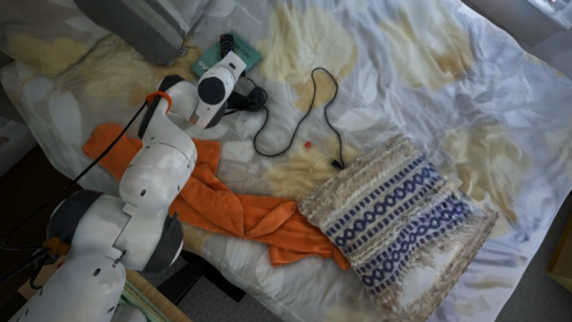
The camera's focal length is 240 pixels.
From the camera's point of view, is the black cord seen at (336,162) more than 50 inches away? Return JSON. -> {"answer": false}
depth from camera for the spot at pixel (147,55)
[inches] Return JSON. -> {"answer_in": 34.4}
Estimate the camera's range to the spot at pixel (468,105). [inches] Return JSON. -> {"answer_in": 39.6}
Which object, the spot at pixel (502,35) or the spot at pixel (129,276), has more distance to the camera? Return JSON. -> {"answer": "spot at pixel (502,35)"}
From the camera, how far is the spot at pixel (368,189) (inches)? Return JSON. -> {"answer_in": 31.2}
